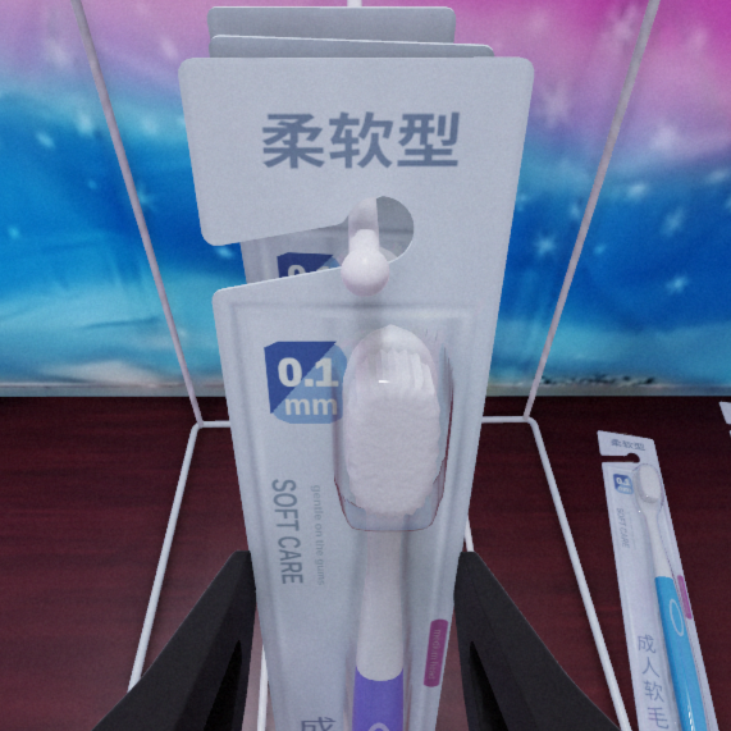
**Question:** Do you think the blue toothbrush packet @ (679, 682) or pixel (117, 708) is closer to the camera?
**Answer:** pixel (117, 708)

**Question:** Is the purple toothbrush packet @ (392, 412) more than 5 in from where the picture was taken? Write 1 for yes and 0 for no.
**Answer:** 0

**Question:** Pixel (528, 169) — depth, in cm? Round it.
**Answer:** approximately 29 cm

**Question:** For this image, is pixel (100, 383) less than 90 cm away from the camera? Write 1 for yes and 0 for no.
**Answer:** 1

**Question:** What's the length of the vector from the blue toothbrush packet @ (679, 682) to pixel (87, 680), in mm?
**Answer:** approximately 313 mm

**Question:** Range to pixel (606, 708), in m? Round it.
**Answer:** approximately 0.29 m

